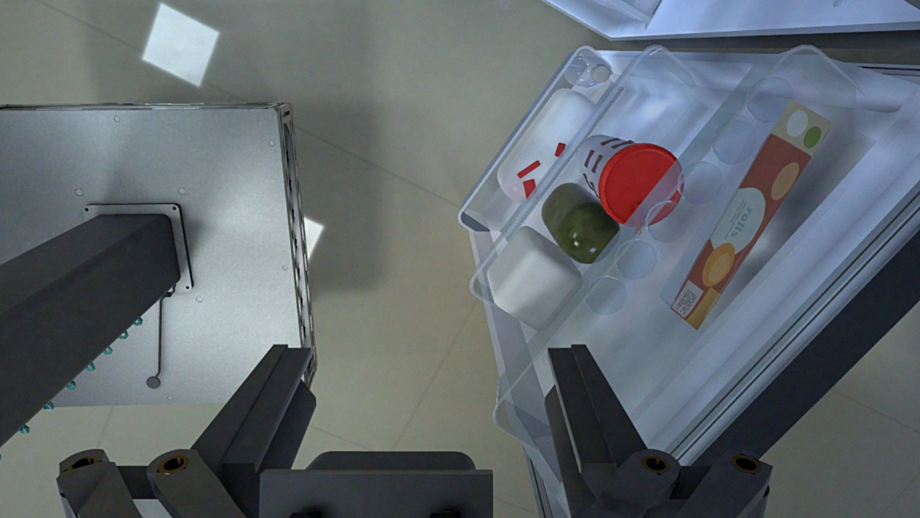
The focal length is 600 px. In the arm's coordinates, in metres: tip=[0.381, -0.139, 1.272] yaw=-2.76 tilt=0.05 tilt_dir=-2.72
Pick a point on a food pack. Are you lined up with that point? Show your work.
Food pack: at (759, 190)
Going straight down, the gripper lands at: (429, 89)
Offset right in the picture ≈ 0.287 m
Offset up in the picture ≈ -0.017 m
Picture right, in the arm's axes = (cos(yaw), sin(yaw)) = (cos(-2.76), sin(-2.76)) = (-0.928, -0.372)
Picture up, in the arm's axes = (-sin(yaw), cos(yaw)) = (0.372, -0.928)
Move = offset right · picture right + offset up · picture up = 0.287 · (-0.928, -0.372) + (-0.017) · (0.372, -0.928) = (-0.273, -0.091) m
Target = tip + move = (0.381, -0.139) + (-0.273, -0.091) = (0.108, -0.230) m
Distance to move = √((-0.273)² + (-0.091)²) = 0.288 m
Lined up (within 0.02 m)? 0.288 ≥ 0.02, so no
